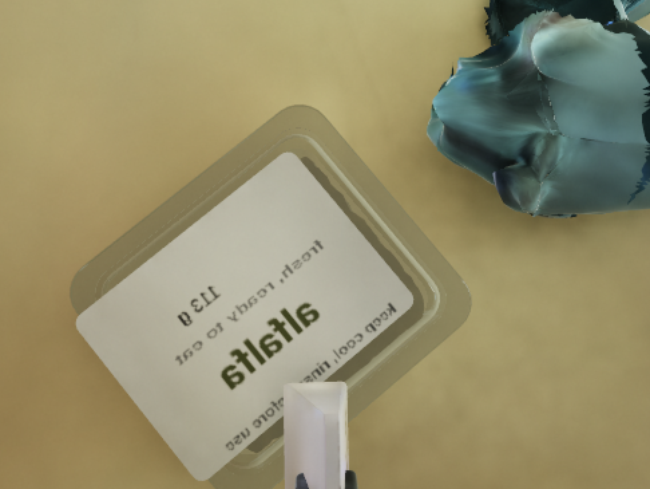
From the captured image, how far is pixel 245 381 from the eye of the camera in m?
0.25

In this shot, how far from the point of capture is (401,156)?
323 millimetres

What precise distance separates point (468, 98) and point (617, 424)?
194 millimetres

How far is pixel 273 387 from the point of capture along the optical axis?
0.811 ft

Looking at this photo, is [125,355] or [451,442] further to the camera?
[451,442]

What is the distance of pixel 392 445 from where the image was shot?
0.994ft

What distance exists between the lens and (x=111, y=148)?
0.32 meters

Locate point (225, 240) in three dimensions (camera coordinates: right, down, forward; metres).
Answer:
(-0.044, -0.002, 0.255)

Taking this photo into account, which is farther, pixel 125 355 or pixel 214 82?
pixel 214 82

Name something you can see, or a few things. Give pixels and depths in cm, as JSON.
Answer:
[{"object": "teal cloth", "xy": [538, 130], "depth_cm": 23.8}]

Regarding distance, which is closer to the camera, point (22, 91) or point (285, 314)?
point (285, 314)

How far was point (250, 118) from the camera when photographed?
0.32m

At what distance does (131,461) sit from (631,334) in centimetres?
27.4

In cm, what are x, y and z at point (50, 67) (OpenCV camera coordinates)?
(-15.2, -9.8, 32.4)

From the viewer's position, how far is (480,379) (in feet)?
1.01

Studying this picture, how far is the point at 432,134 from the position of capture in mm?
274

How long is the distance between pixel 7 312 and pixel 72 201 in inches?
2.66

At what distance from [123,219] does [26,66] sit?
0.335 ft
